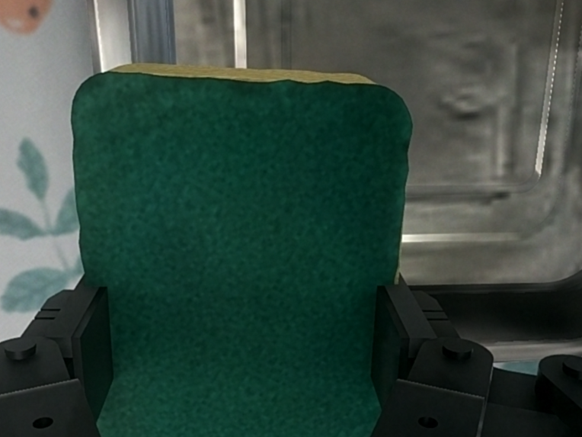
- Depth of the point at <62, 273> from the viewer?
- 23.1 centimeters
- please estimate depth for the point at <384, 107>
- 13.2 centimeters
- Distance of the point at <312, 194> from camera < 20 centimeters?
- yes
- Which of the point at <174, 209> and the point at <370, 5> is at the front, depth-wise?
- the point at <174, 209>
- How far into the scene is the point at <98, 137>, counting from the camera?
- 12.9 centimeters
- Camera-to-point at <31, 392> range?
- 8.8 centimeters
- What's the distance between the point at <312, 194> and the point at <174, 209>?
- 2.8 centimeters
